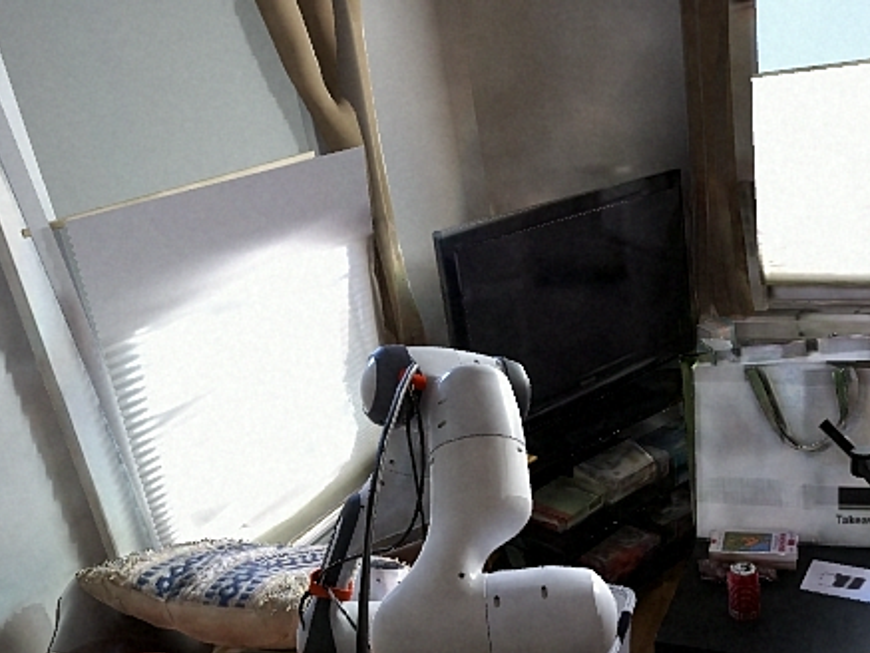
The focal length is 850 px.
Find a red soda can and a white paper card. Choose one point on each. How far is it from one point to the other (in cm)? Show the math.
Red soda can: at (739, 578), depth: about 184.3 cm
White paper card: at (867, 582), depth: about 195.7 cm
Gap across the image: about 32.6 cm
Depth gap = 195.7 - 184.3 = 11.4 cm
Straight-line distance = sqrt(gap across the image^2 + depth gap^2) = sqrt(32.6^2 + 11.4^2) = 34.5 cm
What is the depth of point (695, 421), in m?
2.131
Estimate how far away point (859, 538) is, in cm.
209.2
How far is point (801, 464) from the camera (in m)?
2.079
